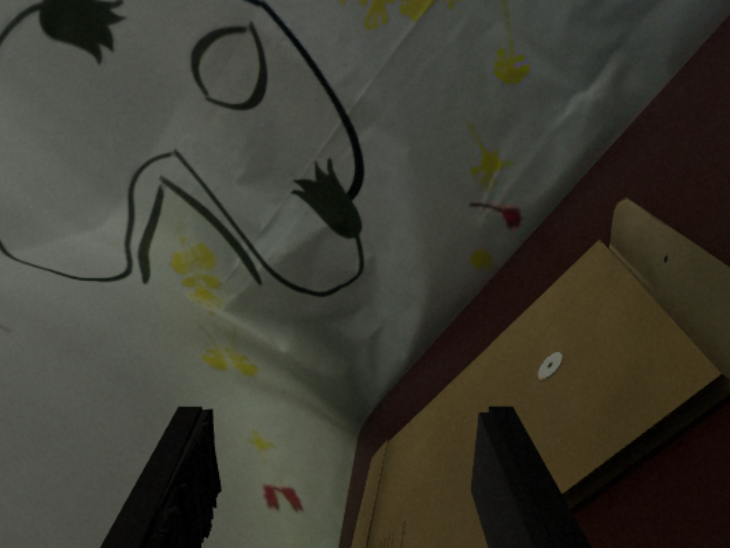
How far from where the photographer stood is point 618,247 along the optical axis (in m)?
0.45

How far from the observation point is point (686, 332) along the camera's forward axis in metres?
0.32

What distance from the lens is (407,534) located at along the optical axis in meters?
0.41

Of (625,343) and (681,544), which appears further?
(625,343)

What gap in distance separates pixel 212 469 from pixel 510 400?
317 millimetres

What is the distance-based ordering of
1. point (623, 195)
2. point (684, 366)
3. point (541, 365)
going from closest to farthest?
point (684, 366) < point (541, 365) < point (623, 195)

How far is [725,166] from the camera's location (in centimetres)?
40.7

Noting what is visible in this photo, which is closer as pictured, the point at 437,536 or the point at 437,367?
the point at 437,536

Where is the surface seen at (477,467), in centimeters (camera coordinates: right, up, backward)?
(3.1, -5.3, -14.5)

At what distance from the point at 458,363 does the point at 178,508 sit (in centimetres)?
51.9

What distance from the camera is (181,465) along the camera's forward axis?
0.12m

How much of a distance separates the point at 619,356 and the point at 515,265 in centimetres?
34.0

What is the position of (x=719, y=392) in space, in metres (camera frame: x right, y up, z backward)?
(0.172, -0.058, -0.263)

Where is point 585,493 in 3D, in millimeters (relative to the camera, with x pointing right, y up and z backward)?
(121, -120, -293)

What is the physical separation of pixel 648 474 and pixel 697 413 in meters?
0.04

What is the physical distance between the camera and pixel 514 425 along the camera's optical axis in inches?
5.37

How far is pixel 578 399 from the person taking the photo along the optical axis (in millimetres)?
340

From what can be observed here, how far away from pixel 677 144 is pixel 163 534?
0.55 meters

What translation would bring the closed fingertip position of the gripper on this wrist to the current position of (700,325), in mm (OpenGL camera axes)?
(193, 21, -155)

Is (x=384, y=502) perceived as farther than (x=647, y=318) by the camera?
Yes

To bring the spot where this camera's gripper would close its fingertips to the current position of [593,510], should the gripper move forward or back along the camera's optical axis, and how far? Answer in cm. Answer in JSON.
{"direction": "forward", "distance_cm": 13.8}

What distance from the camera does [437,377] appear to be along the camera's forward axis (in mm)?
632

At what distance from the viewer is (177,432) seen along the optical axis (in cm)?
13.1

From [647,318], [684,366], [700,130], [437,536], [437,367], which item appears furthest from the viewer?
[437,367]

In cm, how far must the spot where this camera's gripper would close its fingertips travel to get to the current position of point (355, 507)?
47.4

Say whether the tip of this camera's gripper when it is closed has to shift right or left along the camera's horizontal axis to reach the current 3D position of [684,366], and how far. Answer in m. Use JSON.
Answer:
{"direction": "right", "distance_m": 0.172}
